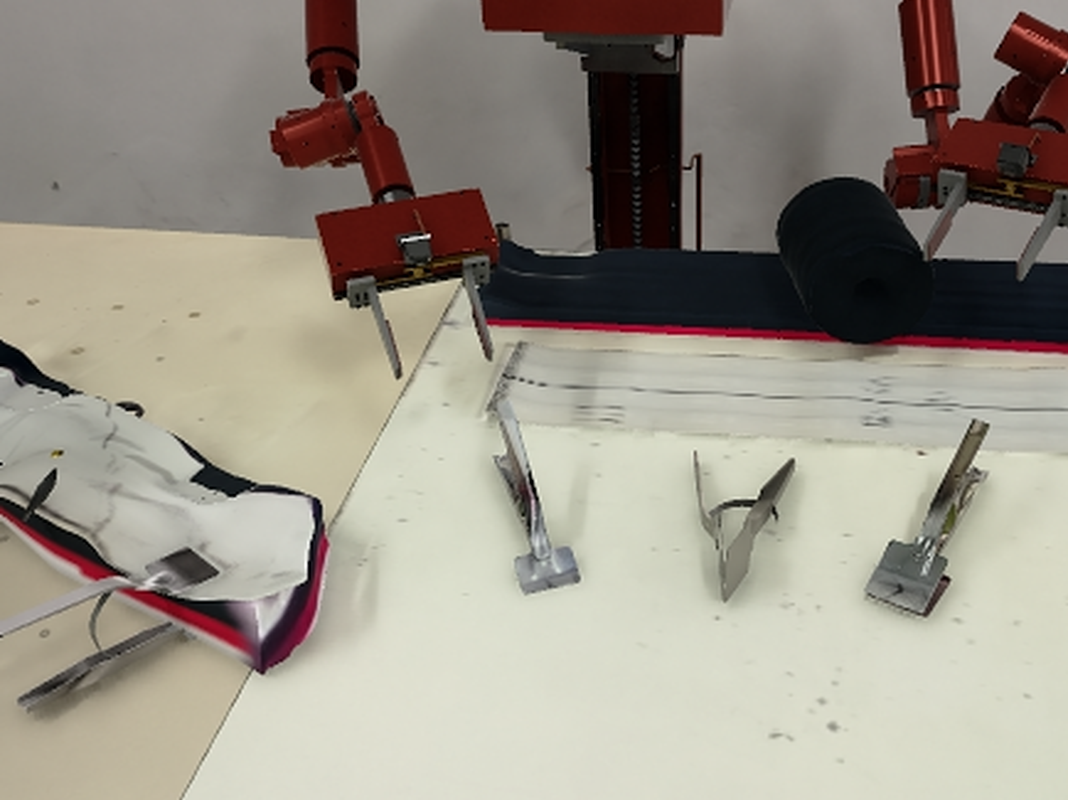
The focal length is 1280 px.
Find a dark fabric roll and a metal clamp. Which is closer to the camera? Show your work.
Dark fabric roll: at (884, 286), depth ≈ 133.1 cm
Metal clamp: at (889, 582), depth ≈ 106.6 cm
Compare the depths: 106.6 < 133.1
Closer: metal clamp
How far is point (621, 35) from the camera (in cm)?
160.4
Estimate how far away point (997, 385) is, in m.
1.33
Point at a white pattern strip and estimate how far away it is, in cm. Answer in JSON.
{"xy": [1020, 395], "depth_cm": 131.9}
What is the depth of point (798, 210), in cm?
138.1
